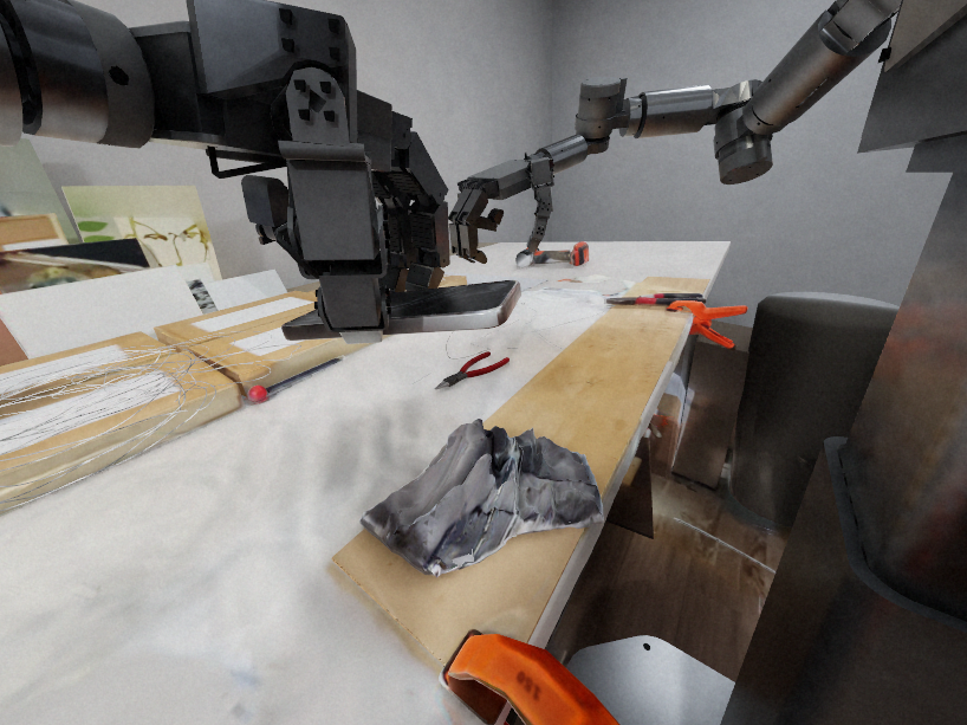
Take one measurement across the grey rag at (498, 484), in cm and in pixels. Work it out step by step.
Actual size ≈ 20.2 cm
Endpoints: (365, 528), (584, 456)
Size in the image = √((584 - 365)² + (528 - 456)²) = 231 px
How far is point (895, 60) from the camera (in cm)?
19.8
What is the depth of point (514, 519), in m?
0.266
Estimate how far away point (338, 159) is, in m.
0.129
